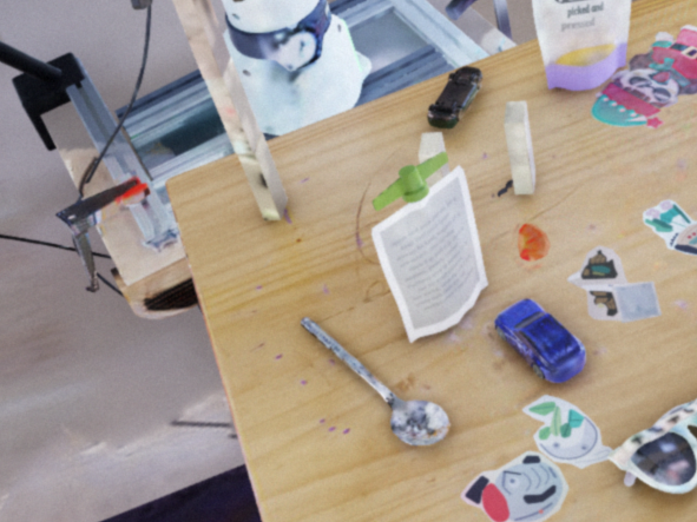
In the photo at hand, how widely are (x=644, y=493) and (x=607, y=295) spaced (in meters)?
0.157

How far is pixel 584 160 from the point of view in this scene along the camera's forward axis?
0.835m

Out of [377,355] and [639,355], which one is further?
[377,355]

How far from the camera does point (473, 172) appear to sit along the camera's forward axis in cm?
85.4

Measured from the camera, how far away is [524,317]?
72.0cm

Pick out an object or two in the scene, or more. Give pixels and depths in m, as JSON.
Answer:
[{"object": "spoon", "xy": [422, 421], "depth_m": 0.702}, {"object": "food pouch", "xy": [428, 290], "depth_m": 0.722}]

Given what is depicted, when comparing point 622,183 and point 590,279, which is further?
point 622,183

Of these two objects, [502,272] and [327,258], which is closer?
[502,272]

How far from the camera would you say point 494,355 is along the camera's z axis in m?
0.728

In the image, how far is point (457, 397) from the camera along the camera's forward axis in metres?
0.711

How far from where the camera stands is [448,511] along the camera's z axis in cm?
65.6

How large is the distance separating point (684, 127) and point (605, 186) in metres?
0.088

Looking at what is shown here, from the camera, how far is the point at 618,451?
2.036ft

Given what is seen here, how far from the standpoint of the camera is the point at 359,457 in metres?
0.697

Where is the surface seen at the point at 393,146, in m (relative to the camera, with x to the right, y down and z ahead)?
(0.038, -0.098, 0.897)

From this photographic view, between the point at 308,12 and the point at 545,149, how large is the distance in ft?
1.389

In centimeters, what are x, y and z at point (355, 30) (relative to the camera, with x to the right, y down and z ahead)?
(1.0, -31.0, 141.3)

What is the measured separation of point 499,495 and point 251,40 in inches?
27.02
